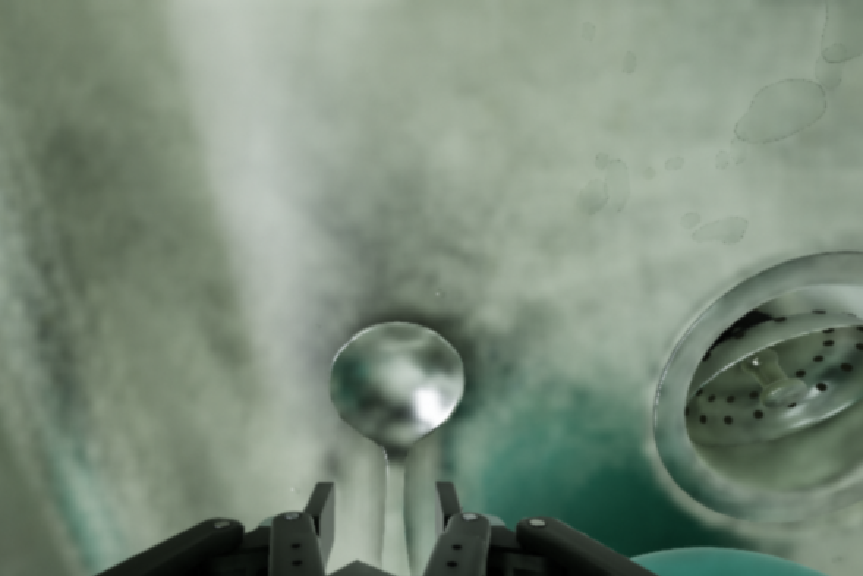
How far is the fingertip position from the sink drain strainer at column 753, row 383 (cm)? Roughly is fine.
Around 17 cm to the sink drain strainer at column 753, row 383.
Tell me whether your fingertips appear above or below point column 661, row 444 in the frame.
The fingertips appear below point column 661, row 444 in the frame.
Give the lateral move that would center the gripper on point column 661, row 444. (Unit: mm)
Looks like 108 mm to the right.
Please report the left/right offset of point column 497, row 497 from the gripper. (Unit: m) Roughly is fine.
Estimate: 0.04 m to the right.
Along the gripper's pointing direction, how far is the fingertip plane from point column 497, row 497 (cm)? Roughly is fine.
Looks like 1 cm.
